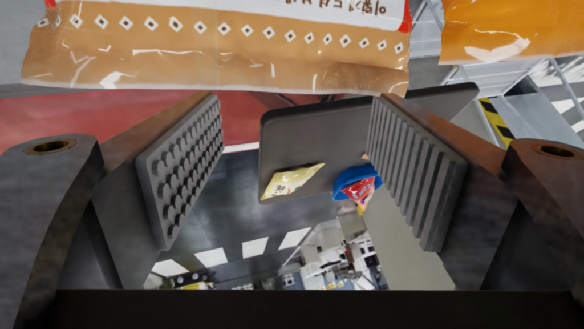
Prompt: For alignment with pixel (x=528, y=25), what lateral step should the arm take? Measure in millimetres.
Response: Right 121 mm

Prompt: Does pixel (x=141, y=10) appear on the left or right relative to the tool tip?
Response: Left

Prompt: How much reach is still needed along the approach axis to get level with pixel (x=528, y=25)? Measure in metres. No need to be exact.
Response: Approximately 0.06 m

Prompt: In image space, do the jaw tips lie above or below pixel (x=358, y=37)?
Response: Below

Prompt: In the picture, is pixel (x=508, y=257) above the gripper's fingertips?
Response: No

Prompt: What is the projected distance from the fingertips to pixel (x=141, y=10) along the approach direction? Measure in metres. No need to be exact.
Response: Approximately 0.02 m

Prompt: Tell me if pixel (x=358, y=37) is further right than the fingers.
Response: Yes

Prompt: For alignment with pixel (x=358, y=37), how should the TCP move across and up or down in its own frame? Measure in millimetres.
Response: Right 29 mm and up 28 mm

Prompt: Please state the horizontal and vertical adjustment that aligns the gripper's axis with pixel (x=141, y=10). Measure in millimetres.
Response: Left 58 mm and up 38 mm

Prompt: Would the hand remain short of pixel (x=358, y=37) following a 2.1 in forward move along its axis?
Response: No

